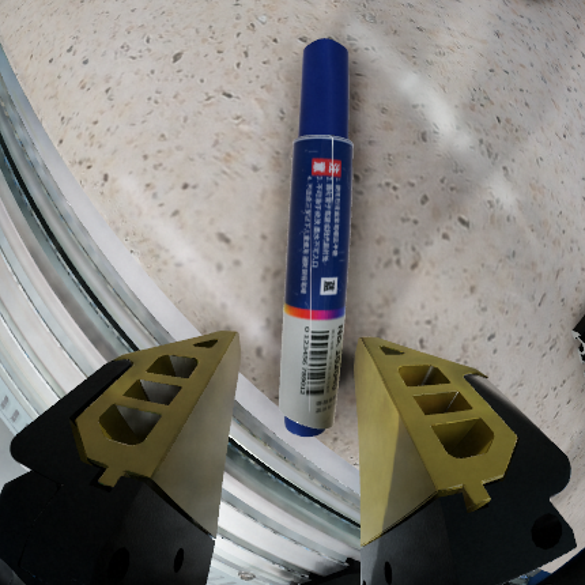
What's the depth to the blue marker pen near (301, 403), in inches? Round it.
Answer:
4
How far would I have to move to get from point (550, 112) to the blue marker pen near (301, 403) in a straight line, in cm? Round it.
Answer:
15
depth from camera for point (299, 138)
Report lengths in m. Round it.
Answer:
0.08
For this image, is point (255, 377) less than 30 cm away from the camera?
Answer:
yes
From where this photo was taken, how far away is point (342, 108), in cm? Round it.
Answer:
8
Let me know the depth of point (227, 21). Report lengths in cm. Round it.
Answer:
8
